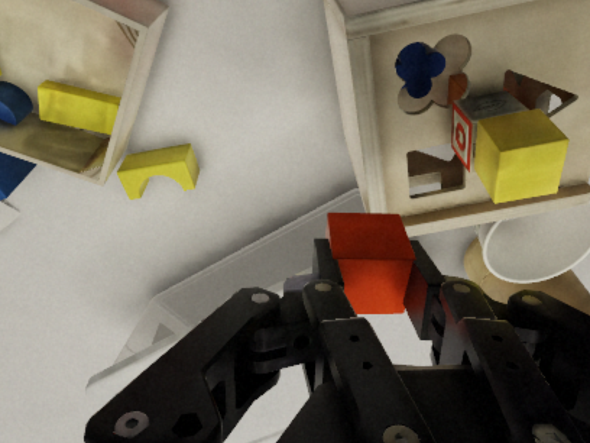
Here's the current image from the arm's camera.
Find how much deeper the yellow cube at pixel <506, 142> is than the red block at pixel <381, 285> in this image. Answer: By about 2.7 cm.
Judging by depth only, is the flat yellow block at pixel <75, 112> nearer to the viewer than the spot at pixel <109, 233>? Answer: yes
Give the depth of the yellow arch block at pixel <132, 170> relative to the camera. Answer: The depth is 36.0 cm.
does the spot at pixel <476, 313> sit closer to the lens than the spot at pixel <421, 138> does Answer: yes
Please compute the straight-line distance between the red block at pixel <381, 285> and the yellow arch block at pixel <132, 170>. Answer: Around 27.4 cm, point to point.
